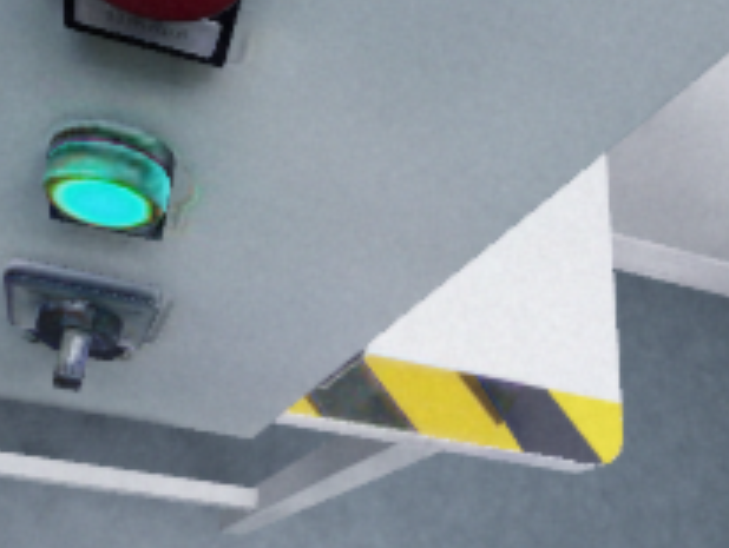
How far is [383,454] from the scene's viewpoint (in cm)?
71.2

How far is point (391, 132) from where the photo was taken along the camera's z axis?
17.7cm

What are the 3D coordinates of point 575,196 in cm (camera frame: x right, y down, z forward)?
(14.8, -5.5, 59.9)

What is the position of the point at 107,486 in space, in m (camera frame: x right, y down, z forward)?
(-0.325, 0.268, 1.031)

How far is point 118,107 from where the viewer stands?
0.574 ft

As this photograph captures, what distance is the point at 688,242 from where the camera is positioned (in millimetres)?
1685

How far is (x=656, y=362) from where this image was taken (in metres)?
1.732

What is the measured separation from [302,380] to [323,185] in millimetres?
157

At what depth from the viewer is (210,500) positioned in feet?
3.513

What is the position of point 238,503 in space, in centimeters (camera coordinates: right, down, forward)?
(-16.6, 30.3, 108.2)

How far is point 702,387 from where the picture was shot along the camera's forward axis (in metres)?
1.751

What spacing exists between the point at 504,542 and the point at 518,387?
1.030 meters

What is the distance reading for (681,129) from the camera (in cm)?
134.7

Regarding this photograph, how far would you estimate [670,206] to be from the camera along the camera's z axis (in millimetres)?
1566
